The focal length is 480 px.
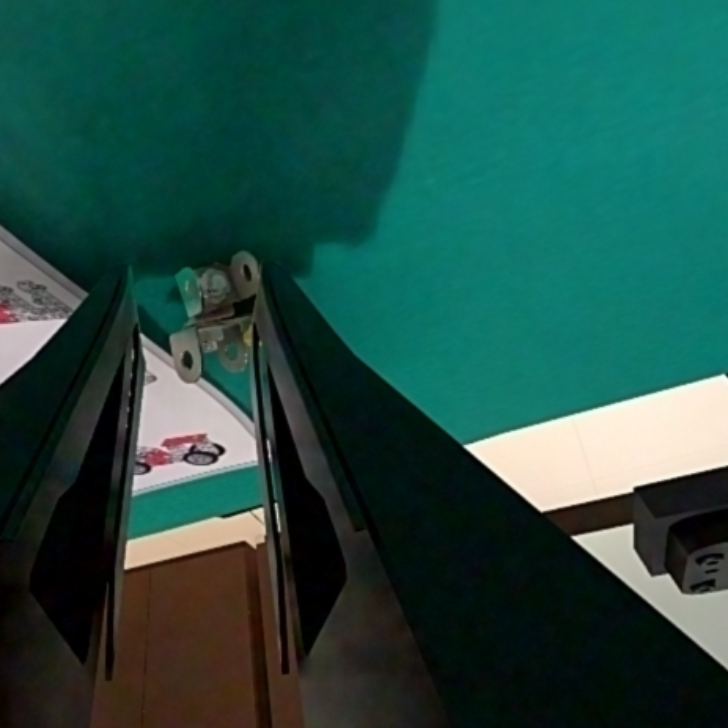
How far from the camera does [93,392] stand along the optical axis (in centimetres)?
5.9

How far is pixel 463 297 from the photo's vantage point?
13.1cm

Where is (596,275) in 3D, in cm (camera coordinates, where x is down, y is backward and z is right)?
(-2.7, -13.6, 5.1)

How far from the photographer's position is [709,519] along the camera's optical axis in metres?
0.263

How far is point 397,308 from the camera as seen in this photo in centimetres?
12.9

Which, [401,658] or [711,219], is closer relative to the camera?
[401,658]

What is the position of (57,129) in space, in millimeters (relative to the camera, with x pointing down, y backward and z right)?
(-40, -65, -53)

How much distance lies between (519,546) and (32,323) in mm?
98

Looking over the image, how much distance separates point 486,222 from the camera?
112 millimetres

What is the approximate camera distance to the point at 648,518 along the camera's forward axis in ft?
0.890

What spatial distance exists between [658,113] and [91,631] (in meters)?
0.130

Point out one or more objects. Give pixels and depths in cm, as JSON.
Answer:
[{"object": "metal bracket assembly", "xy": [216, 312], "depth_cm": 10.1}]

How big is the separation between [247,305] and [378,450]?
6.9cm

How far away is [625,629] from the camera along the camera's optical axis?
4.7cm

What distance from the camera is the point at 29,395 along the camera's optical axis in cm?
5.2

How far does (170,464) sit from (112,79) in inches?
5.13
